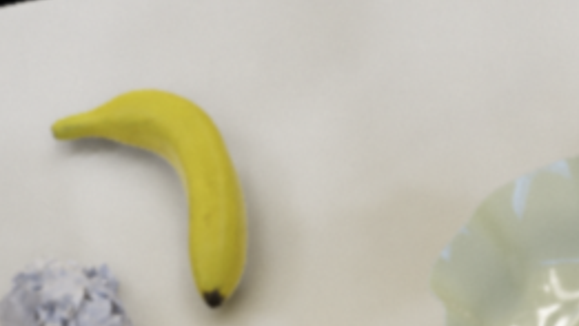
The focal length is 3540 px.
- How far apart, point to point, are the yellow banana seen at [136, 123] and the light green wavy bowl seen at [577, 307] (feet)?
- 1.0 feet
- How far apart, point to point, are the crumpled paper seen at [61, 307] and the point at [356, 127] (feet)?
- 0.8 feet
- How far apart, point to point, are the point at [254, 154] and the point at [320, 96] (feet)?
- 0.2 feet
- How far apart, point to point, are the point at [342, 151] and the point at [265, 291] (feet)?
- 0.4 feet
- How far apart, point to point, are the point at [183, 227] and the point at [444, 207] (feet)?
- 0.5 feet
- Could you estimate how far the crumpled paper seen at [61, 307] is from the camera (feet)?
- 6.6 feet
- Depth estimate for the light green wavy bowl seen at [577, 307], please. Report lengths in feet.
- 6.6 feet
